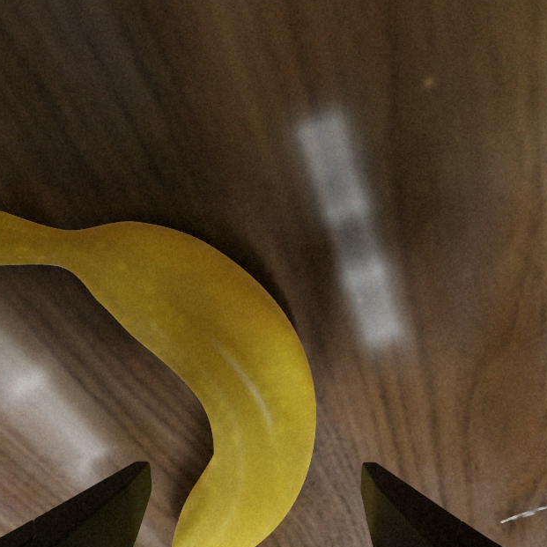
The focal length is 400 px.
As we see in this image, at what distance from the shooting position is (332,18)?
0.091m

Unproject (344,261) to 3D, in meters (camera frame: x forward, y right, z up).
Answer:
(0.122, 0.022, 0.004)

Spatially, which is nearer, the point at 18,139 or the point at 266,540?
the point at 18,139

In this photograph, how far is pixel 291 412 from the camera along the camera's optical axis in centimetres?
11.2

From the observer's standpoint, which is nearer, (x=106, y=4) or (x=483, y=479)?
(x=106, y=4)

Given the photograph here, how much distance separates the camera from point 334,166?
0.355 ft

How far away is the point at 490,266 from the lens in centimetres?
12.4

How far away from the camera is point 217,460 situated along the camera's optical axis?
0.125 meters

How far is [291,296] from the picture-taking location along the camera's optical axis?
0.129 meters

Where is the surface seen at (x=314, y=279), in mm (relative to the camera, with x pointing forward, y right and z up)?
(126, 13, -2)

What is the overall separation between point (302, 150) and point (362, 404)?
0.100 m

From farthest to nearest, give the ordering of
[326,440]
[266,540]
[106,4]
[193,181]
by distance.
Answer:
[266,540], [326,440], [193,181], [106,4]

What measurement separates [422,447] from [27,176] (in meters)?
0.174

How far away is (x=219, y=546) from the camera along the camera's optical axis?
14.2cm

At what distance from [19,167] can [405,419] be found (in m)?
0.158

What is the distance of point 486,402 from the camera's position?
154 millimetres

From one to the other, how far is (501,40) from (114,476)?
146 millimetres
